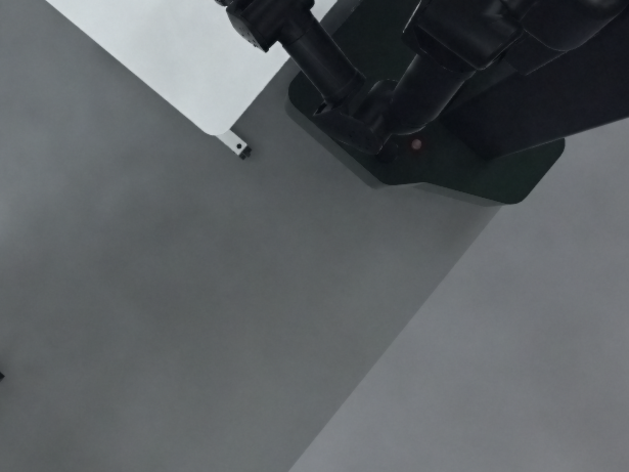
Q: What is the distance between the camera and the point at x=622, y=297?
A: From where the picture was taken, the point at x=622, y=297 is about 2.44 m away.
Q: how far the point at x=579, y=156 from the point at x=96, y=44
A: The Euclidean distance from the point at x=579, y=156 to the point at x=96, y=44 measures 1.57 m.
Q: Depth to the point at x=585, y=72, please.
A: The point at x=585, y=72 lies at roughly 1.29 m from the camera.
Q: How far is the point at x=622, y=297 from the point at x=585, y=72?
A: Measured point to point, the point at x=622, y=297 and the point at x=585, y=72 are 1.34 m apart.
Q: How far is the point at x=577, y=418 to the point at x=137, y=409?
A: The 3D distance between the point at x=577, y=418 and the point at x=137, y=409 comes to 1.35 m.
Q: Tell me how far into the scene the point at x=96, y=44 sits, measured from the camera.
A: Measured from the camera, the point at x=96, y=44 is 2.30 m away.
